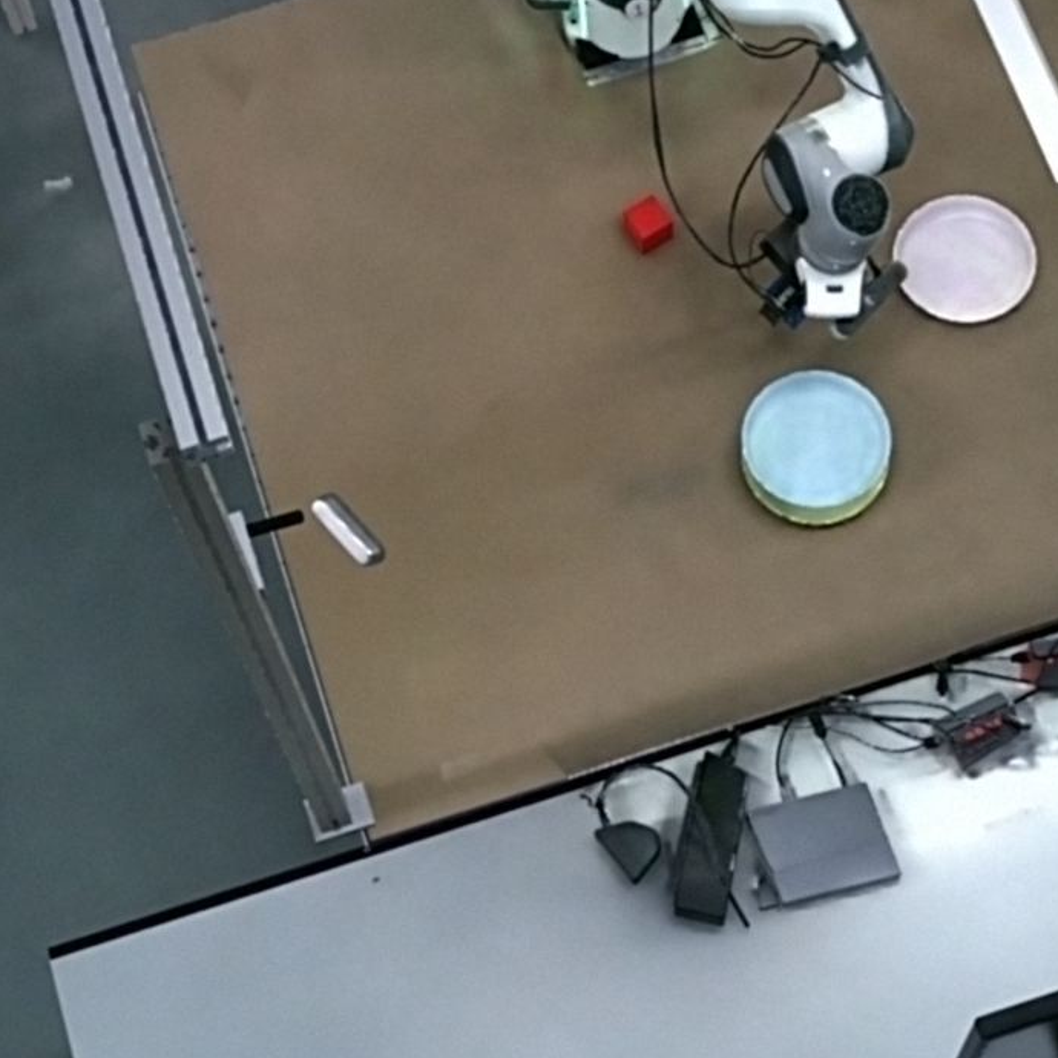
Input: Q: distance between the blue plate located at (801, 430) and the plate located at (972, 243)? Tell me briefly.
Output: 38 cm
Input: Find the true width of the blue plate located at (801, 430). Tell me briefly.
Output: That'd be about 19 cm.
Input: Would the small computer located at (799, 857) go between two walls 21 cm apart? Yes or no?
Output: Yes
Input: Depth estimate for the big adapter located at (721, 785), please. Tell me briefly.
Output: Maybe 335 cm.
